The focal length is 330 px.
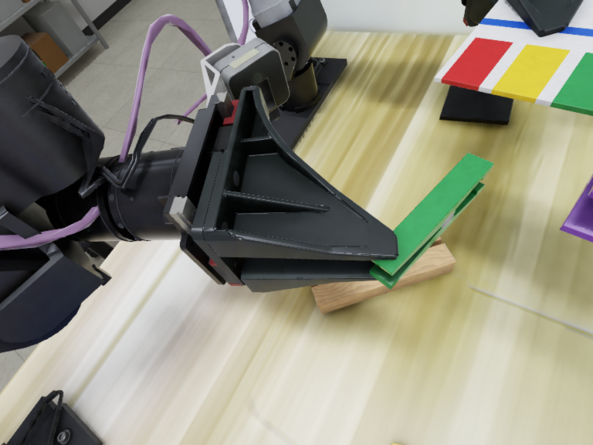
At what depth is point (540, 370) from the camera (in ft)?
0.972

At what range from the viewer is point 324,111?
1.727 ft

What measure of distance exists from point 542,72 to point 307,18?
0.313 metres

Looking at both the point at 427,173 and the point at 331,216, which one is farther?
the point at 427,173

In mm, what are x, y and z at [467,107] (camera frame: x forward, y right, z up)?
(454, 218, 149)

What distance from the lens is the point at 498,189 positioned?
1.288ft

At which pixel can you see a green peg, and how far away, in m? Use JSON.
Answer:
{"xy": [419, 232], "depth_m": 0.148}

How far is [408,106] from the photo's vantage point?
492 millimetres

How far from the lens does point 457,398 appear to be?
29.6cm

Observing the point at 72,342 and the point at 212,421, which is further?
the point at 72,342

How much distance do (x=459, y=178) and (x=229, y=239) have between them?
10.7cm

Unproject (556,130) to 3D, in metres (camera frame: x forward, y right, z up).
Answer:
(0.419, 0.298, 0.107)

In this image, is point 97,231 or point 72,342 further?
point 72,342

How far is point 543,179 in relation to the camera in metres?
0.388

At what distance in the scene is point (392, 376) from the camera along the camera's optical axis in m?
0.313

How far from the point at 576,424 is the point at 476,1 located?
0.317 metres

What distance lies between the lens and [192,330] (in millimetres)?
375
